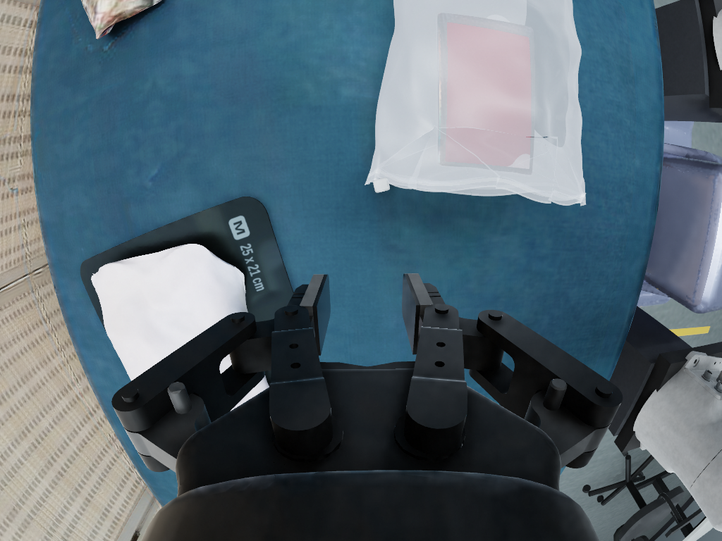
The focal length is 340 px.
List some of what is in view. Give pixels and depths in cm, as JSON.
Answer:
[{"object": "translucent white bag", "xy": [474, 72], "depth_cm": 18.9}]

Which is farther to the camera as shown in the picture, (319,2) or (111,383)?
(111,383)

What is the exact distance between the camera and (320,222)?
27.2cm

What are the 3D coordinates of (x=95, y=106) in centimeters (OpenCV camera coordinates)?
(-26.3, -16.3, 23.1)

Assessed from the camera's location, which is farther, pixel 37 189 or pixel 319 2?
pixel 37 189

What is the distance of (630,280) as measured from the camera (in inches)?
11.23

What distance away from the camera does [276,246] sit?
0.908 feet

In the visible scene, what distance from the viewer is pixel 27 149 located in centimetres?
31.3

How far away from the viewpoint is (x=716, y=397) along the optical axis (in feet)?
0.765

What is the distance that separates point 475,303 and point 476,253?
0.048 m

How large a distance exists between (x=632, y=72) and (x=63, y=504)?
3.101 feet

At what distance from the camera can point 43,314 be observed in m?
0.430

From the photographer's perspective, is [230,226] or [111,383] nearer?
[230,226]

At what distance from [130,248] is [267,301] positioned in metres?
0.154

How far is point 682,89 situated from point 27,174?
959 mm

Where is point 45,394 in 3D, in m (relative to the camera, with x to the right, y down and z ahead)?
(-0.546, 0.214, 0.370)

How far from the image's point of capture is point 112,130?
9.50 inches

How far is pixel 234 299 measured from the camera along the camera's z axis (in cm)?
27.7
